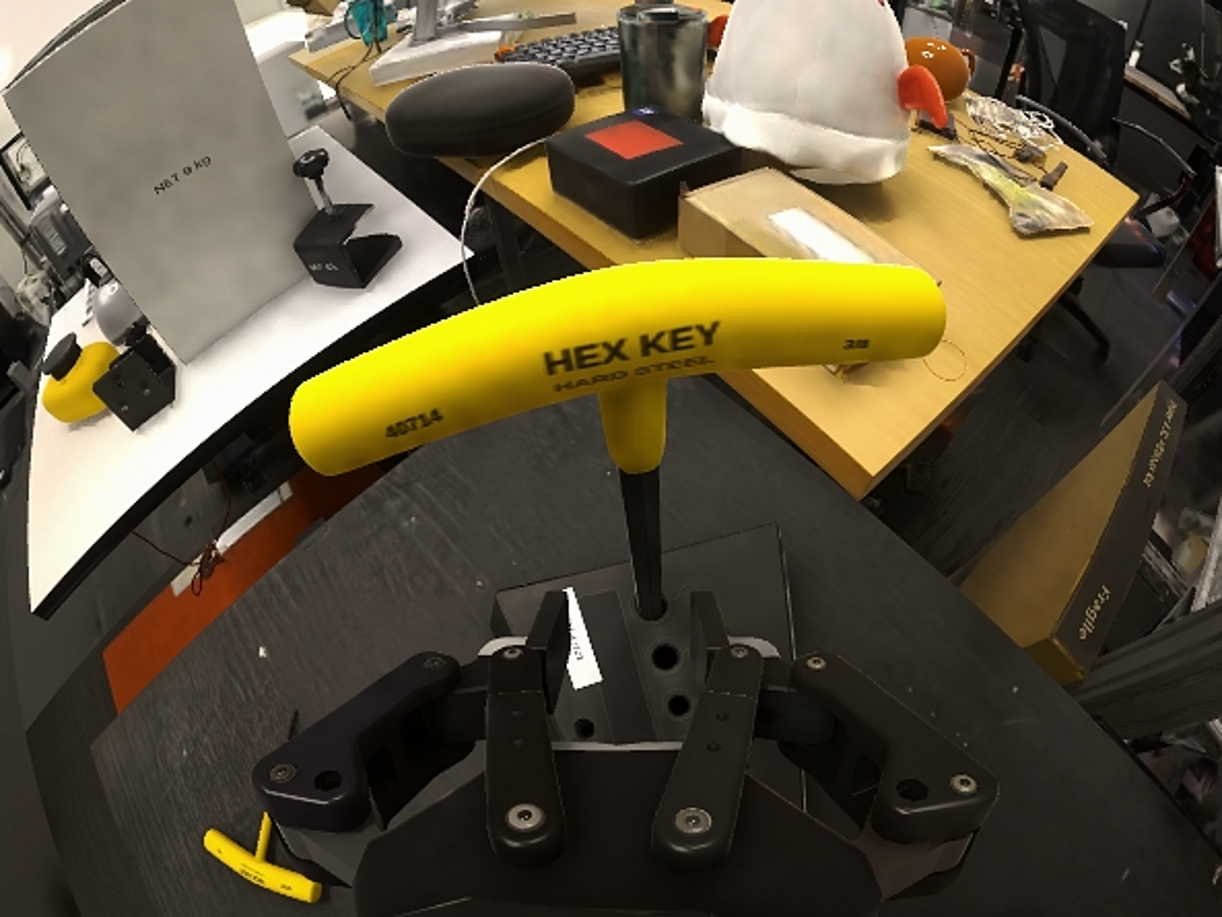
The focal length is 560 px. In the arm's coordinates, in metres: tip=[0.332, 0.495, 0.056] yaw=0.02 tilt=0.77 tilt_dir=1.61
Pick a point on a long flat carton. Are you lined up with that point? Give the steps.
Long flat carton: pixel (1054, 586)
Going straight down, the gripper lands at: (636, 656)
Offset right in the image ≈ 0.355 m
Offset up in the image ≈ 0.073 m
Image right, in the arm's axes = (cos(yaw), sin(yaw)) = (cos(0.02), sin(0.02)) = (1.000, 0.020)
Image up, in the arm's axes = (-sin(yaw), cos(yaw)) = (-0.020, 1.000)
Move = offset right × image right + offset up × image up = 0.355 × (1.000, 0.020) + 0.073 × (-0.020, 1.000) = (0.354, 0.080) m
Target = tip + move = (0.332, 0.495) + (0.354, 0.080) = (0.686, 0.575) m
Length of the move = √(0.354² + 0.080²) = 0.363 m
Lined up (within 0.02 m)? 0.363 ≥ 0.02, so no
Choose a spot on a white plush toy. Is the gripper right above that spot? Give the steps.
White plush toy: pixel (790, 73)
Going straight down, the gripper lands at: (636, 656)
Offset right in the image ≈ 0.101 m
Offset up in the image ≈ 0.339 m
Image right, in the arm's axes = (cos(yaw), sin(yaw)) = (cos(0.02), sin(0.02)) = (1.000, 0.020)
Image up, in the arm's axes = (-sin(yaw), cos(yaw)) = (-0.020, 1.000)
Move = offset right × image right + offset up × image up = 0.101 × (1.000, 0.020) + 0.339 × (-0.020, 1.000) = (0.094, 0.341) m
Target = tip + move = (0.332, 0.495) + (0.094, 0.341) = (0.426, 0.836) m
Length of the move = √(0.094² + 0.341²) = 0.354 m
Lined up (within 0.02 m)? 0.354 ≥ 0.02, so no
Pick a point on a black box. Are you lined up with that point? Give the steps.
Black box: pixel (639, 202)
Going straight down, the gripper lands at: (636, 656)
Offset right in the image ≈ -0.002 m
Offset up in the image ≈ 0.296 m
Image right, in the arm's axes = (cos(yaw), sin(yaw)) = (cos(0.02), sin(0.02)) = (1.000, 0.020)
Image up, in the arm's axes = (-sin(yaw), cos(yaw)) = (-0.020, 1.000)
Move = offset right × image right + offset up × image up = -0.002 × (1.000, 0.020) + 0.296 × (-0.020, 1.000) = (-0.008, 0.296) m
Target = tip + move = (0.332, 0.495) + (-0.008, 0.296) = (0.324, 0.791) m
Length of the move = √((-0.008)² + 0.296²) = 0.296 m
Lined up (within 0.02 m)? 0.296 ≥ 0.02, so no
